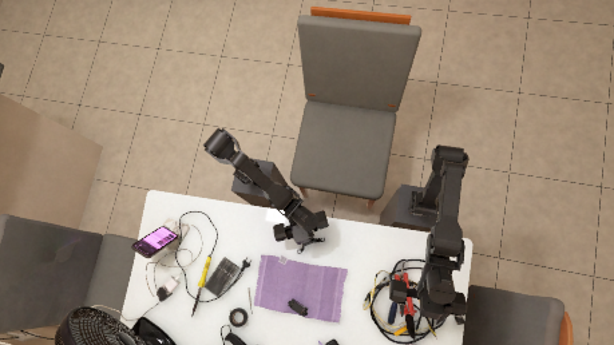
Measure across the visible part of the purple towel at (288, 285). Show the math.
Physical span ≈ 30.6 cm
Edges: (258, 279), (342, 296)
Span in the image = √((342 − 258)² + (296 − 279)²) = 86 px
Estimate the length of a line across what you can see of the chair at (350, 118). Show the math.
Physical span ≈ 74.6 cm
Edges: (343, 195), (360, 11)
Span in the image = √((360 − 343)² + (195 − 11)²) = 185 px
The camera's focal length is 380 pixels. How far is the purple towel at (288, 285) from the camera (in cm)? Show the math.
Depth = focal length × physical span ÷ span in the image = 380 × 30.6 ÷ 86 = 135.2 cm
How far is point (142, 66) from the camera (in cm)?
254.0
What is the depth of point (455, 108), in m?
2.18
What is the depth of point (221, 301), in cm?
140.2
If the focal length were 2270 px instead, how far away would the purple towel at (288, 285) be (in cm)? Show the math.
Depth = focal length × physical span ÷ span in the image = 2270 × 30.6 ÷ 86 = 807.7 cm
